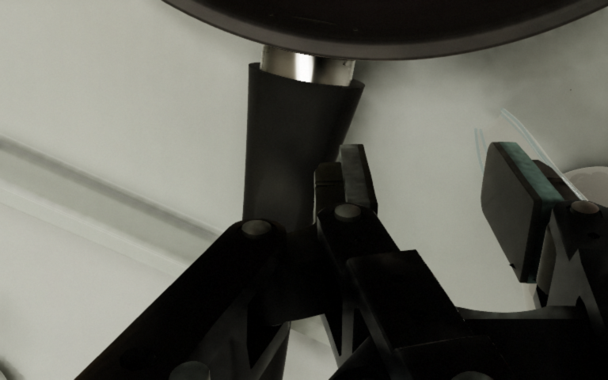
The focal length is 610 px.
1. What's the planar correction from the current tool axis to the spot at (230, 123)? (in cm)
left: 6.8 and down: 3.1
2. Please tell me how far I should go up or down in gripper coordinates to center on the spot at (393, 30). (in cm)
up: 2.5
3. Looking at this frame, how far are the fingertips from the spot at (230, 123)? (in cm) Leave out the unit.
14.5
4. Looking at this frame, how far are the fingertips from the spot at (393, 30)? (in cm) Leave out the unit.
7.4
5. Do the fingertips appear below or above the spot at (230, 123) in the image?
below
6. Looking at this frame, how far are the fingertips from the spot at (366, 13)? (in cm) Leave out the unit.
9.1
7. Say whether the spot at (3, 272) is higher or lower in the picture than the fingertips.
lower
